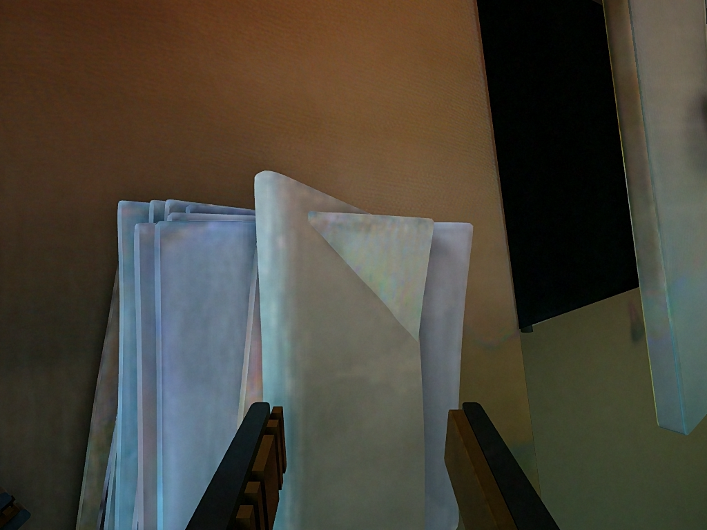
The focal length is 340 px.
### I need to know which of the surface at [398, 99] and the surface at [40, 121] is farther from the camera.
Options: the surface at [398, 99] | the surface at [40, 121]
the surface at [398, 99]

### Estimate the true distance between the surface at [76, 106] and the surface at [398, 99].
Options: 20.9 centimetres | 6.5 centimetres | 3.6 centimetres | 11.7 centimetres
20.9 centimetres

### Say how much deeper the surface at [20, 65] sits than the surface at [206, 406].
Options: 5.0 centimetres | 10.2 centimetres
5.0 centimetres

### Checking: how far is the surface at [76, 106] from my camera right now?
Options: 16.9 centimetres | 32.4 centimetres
16.9 centimetres

